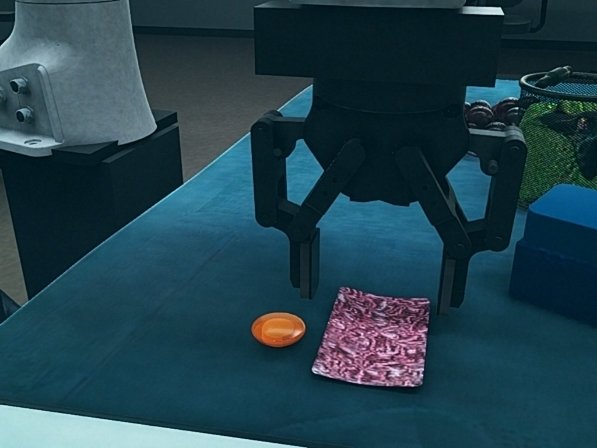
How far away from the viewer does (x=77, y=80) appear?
0.63 m

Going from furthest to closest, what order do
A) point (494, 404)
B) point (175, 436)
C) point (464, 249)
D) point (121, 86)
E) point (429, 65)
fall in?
point (121, 86) → point (464, 249) → point (494, 404) → point (175, 436) → point (429, 65)

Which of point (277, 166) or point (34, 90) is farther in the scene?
point (34, 90)

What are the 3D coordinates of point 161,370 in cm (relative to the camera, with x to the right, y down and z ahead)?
(-7.1, 7.6, 33.0)

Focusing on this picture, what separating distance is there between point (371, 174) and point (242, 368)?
12.1 cm

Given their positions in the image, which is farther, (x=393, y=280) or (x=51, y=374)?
(x=393, y=280)

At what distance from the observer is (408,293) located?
1.310ft

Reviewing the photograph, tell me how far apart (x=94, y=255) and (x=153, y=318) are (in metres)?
0.10

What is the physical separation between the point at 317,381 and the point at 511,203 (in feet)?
0.43

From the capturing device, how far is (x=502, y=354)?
1.121 feet

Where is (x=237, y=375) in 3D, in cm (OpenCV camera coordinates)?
(-3.1, 7.8, 32.5)

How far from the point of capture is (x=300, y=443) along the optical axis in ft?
0.90

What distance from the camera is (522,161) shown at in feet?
0.99

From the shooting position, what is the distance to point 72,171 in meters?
0.65

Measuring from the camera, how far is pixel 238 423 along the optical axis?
294mm

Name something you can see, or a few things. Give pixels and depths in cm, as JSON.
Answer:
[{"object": "mesh container", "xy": [545, 93], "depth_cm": 47.1}, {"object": "orange disc", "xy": [280, 324], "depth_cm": 35.3}]

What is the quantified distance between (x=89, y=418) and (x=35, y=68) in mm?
439

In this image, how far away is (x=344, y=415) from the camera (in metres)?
0.30
